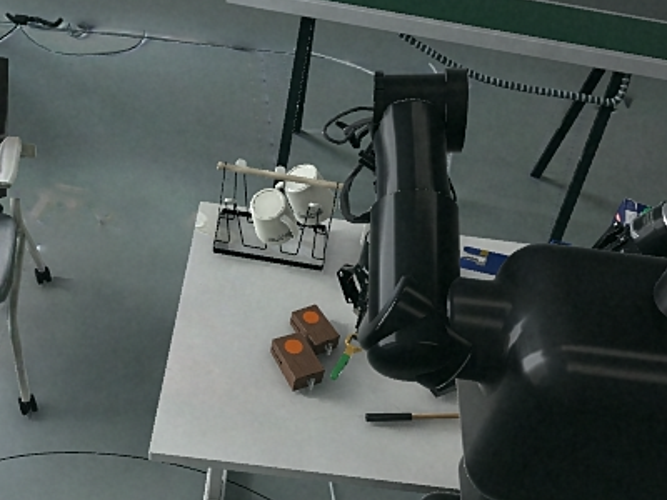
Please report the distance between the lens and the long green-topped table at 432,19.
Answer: 235 centimetres.
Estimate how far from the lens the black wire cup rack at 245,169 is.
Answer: 135 centimetres.
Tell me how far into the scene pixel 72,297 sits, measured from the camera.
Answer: 225 centimetres.
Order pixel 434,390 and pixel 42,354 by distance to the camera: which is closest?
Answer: Pixel 434,390.
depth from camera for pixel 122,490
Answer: 181 centimetres.
